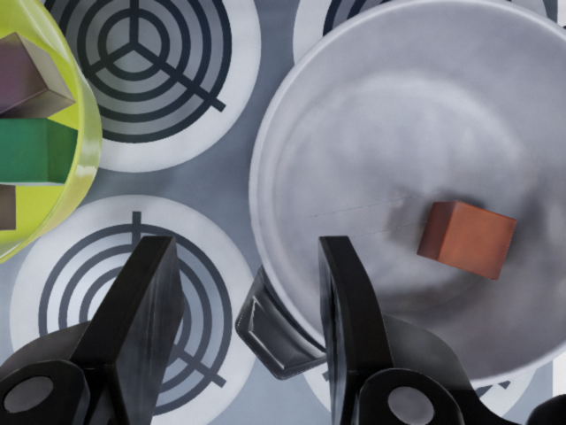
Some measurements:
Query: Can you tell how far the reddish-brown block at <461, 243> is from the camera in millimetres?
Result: Roughly 155 millimetres.
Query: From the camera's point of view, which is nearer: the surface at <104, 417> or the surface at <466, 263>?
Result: The surface at <104, 417>.
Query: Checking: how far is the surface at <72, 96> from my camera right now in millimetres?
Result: Roughly 179 millimetres.
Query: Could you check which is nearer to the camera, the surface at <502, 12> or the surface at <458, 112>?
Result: The surface at <502, 12>.
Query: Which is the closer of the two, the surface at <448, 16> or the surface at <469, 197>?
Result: The surface at <448, 16>.
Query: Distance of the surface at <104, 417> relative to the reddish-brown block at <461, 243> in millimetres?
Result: Roughly 139 millimetres.
